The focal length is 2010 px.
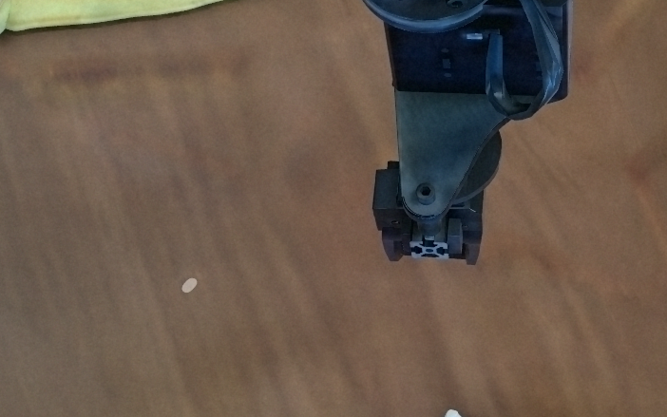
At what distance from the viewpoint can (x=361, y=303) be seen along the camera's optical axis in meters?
0.632

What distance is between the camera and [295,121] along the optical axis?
65.7 cm

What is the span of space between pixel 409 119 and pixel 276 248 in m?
0.129

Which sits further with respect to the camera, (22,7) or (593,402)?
(22,7)

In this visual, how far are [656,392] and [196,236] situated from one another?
6.02 inches

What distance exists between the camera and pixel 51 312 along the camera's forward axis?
2.085 feet

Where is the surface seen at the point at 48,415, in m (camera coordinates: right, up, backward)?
(-0.088, -0.064, -0.623)

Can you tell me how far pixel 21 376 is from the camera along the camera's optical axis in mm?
628

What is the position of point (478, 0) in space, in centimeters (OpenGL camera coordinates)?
(3.5, 5.0, -48.3)

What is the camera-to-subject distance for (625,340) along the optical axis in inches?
24.57

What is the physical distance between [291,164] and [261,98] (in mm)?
26

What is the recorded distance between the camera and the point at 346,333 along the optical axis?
2.063 feet

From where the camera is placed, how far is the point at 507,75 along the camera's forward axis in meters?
0.513

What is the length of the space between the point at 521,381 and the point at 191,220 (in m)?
0.117

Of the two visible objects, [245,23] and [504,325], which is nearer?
[504,325]

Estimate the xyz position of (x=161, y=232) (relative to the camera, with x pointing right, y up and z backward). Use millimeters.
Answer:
(-55, -8, -644)

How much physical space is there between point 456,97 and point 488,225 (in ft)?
0.403

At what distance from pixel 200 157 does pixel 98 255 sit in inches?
1.83

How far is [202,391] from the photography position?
0.624 m

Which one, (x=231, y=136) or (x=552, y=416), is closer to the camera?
(x=552, y=416)

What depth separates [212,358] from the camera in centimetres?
62.7
